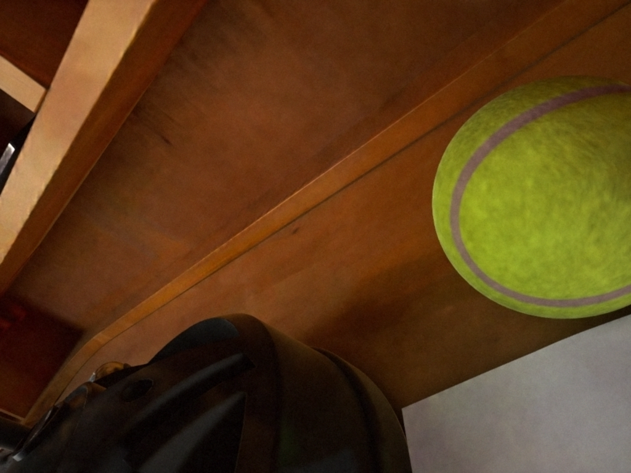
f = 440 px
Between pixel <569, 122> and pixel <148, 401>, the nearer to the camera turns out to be pixel <569, 122>.
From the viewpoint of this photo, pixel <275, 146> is 348 millimeters away.
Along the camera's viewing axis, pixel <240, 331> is 152 millimeters out.
